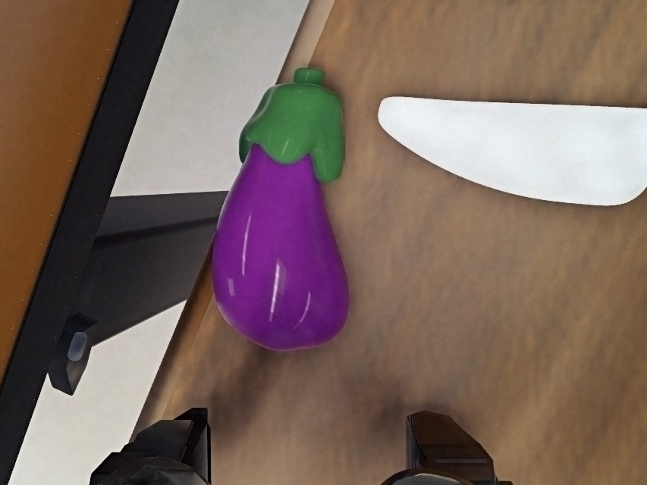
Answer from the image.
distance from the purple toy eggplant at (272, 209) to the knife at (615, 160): 8.9cm
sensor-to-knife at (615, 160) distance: 17.9cm
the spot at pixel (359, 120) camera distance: 19.4cm
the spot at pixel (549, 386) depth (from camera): 19.3cm
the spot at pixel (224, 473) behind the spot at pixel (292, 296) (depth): 2.9cm
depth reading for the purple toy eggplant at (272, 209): 18.2cm
